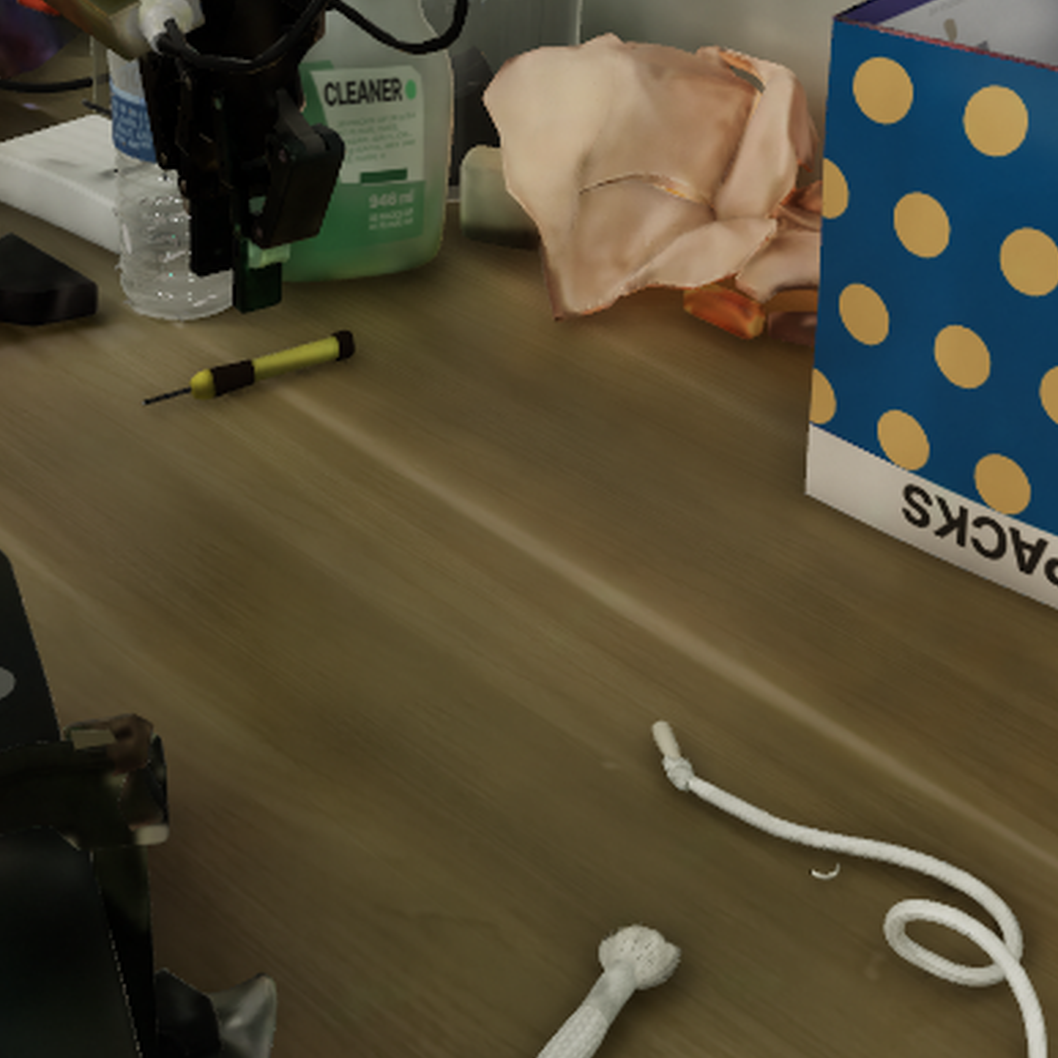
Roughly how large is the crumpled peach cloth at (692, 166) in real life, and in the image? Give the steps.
Actual size: about 16.3 cm
Edges: (505, 185), (814, 155)
Apparent size = sqrt((814 - 505)^2 + (185 - 155)^2) = 310 px
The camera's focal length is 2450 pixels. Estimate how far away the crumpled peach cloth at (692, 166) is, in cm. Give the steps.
Depth = focal length * actual size / apparent size = 2450 * 16.3 / 310 = 128.8 cm
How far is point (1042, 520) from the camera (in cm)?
101.0
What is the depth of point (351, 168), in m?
1.242
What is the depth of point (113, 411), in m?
1.139
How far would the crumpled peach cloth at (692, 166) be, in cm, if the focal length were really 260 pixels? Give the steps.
Depth = focal length * actual size / apparent size = 260 * 16.3 / 310 = 13.7 cm
